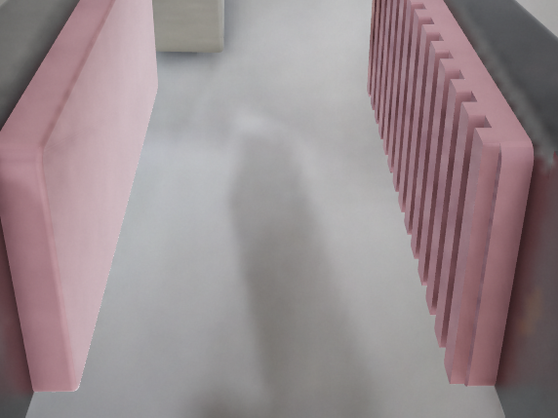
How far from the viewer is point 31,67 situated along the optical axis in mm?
62

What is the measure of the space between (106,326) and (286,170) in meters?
0.043

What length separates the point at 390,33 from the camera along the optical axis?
0.090 m

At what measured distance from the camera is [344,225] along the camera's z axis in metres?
0.156

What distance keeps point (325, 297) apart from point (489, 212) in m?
0.102

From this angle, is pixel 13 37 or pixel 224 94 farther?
pixel 224 94

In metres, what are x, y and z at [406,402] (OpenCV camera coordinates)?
(0.023, 0.035, 0.153)

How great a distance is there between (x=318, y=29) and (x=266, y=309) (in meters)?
0.053

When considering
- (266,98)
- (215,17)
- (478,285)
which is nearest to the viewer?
(478,285)

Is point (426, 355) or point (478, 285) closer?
point (478, 285)

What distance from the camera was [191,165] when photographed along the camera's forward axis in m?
0.157

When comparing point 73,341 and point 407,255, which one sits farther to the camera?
point 407,255

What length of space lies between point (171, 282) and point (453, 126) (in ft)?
0.333

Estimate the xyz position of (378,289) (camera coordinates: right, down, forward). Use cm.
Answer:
(1.8, 1.5, 15.5)

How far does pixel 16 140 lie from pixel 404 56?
0.041 meters

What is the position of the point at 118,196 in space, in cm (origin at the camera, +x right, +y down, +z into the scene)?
(-1.5, -0.1, 7.8)

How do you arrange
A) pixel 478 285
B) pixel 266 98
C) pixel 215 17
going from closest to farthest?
pixel 478 285 < pixel 215 17 < pixel 266 98

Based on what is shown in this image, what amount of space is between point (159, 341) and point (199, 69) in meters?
0.050

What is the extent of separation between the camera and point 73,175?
6.0cm

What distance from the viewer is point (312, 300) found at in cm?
15.5

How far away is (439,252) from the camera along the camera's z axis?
0.215 feet

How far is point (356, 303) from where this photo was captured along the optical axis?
0.507 ft

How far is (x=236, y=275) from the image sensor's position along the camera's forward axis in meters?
0.155
